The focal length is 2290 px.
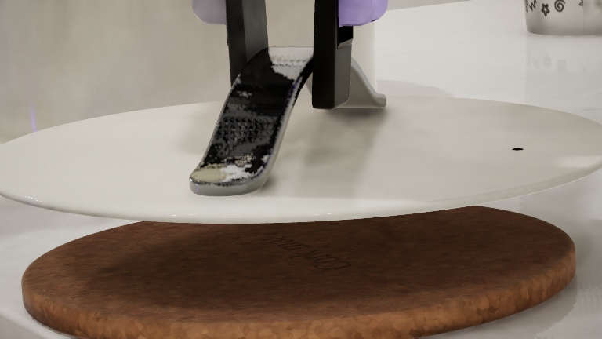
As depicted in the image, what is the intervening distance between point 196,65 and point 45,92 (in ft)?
0.230

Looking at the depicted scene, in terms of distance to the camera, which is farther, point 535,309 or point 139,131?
point 139,131

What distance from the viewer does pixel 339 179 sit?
2.286 feet

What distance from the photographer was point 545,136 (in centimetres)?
75.6

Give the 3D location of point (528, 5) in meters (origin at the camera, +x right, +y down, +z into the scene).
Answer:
(0.135, -0.097, 1.363)

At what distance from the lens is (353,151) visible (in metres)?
0.739

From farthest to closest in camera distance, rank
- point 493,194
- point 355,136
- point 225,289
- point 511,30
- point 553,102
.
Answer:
point 511,30 → point 553,102 → point 355,136 → point 225,289 → point 493,194

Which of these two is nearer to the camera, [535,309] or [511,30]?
[535,309]

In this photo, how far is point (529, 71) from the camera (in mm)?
1211

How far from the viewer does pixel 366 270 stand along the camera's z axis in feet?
2.409

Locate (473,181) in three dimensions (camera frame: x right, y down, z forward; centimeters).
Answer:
(5.2, 0.4, 68.7)

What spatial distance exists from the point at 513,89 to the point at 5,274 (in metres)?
0.417

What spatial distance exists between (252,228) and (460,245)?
84 mm

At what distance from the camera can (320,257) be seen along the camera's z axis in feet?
2.481

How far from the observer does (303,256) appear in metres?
0.760

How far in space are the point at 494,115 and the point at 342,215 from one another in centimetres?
15.6

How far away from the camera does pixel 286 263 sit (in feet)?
2.464
